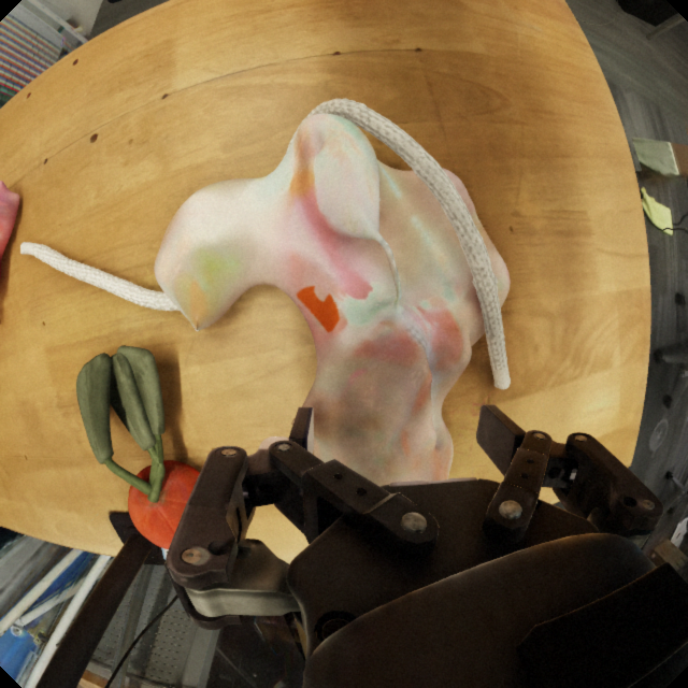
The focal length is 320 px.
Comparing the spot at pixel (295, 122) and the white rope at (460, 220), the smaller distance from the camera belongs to the white rope at (460, 220).
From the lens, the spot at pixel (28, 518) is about 27.0cm away.
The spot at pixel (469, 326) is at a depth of 19.2cm.
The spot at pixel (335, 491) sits 7.9cm from the camera.
